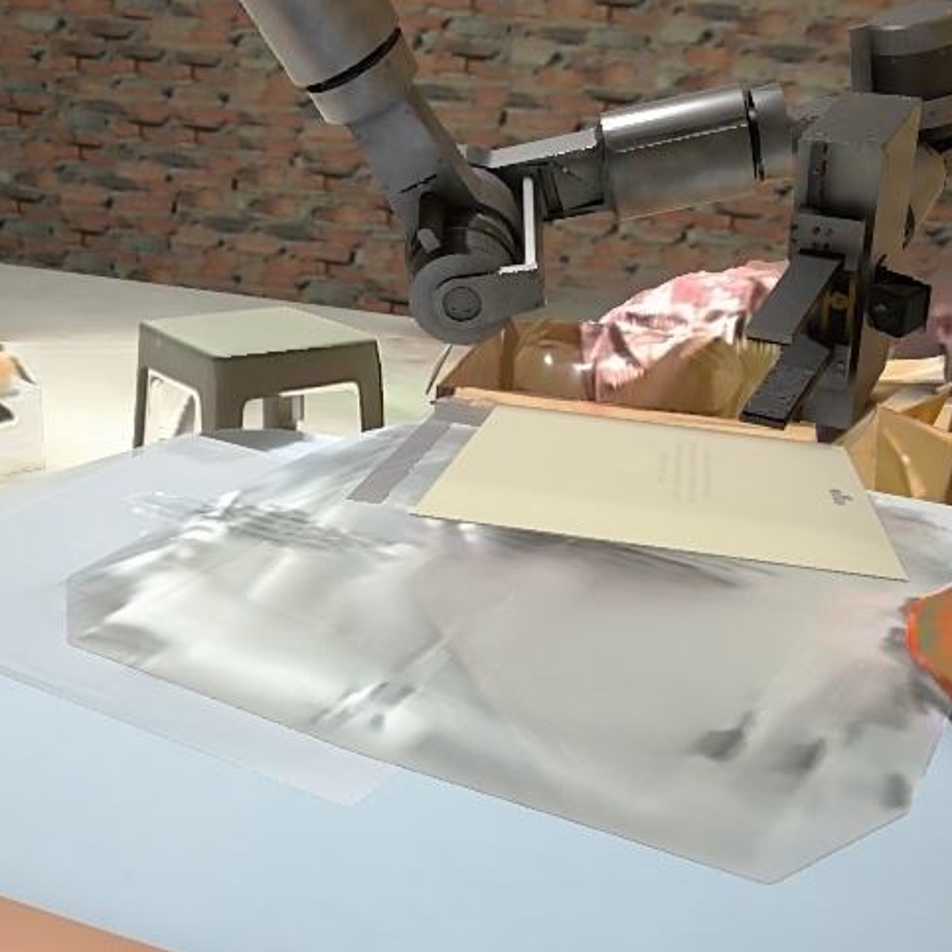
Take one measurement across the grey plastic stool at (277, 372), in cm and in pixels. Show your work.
True size ≈ 39.2 cm
Edges: (136, 382), (381, 365)
Size in the image = √((381 − 136)² + (382 − 365)²) = 246 px
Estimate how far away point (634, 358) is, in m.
2.087
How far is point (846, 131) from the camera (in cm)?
64.0
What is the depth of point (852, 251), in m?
0.642
